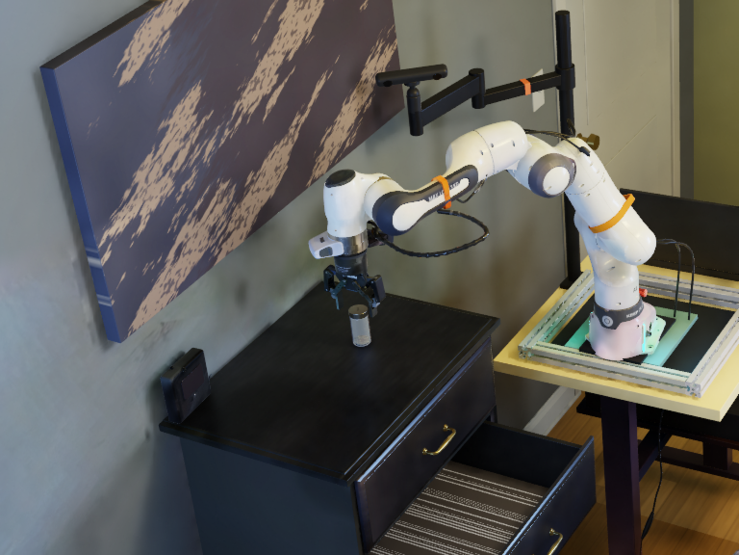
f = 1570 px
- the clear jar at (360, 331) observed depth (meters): 3.62
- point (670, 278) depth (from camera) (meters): 4.27
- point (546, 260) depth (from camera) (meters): 5.05
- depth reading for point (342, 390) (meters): 3.50
